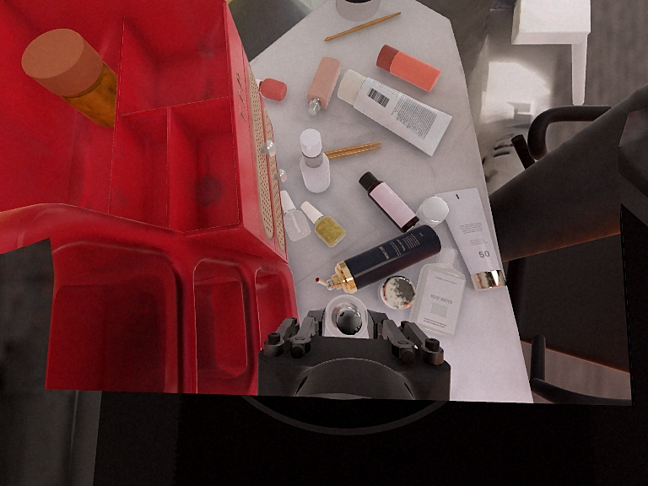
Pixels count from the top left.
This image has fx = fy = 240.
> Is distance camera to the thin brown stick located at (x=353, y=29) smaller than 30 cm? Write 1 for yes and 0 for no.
0
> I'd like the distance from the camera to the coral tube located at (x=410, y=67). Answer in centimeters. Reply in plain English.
The camera is 37.9 cm from the coral tube located at (x=410, y=67).
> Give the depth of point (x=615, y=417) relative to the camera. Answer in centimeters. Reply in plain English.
Estimated at 1.3 cm.
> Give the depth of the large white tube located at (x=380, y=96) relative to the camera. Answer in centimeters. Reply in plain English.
Around 35.9 cm.
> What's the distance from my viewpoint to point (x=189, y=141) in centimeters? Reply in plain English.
Somewhere near 21.3 cm.
